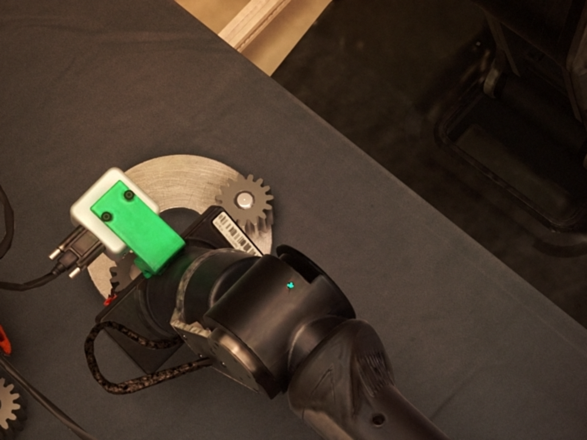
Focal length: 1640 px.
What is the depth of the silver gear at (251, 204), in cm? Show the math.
Actual size ~ 4.7 cm
Edge pixels: (227, 180), (272, 224)
Apparent size = sqrt((272 - 227)**2 + (224 - 180)**2) = 63 px
Depth = focal length * actual size / apparent size = 1640 * 4.7 / 63 = 122.3 cm
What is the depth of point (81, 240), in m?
1.002
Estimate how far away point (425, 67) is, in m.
1.915
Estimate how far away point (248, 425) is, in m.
1.137
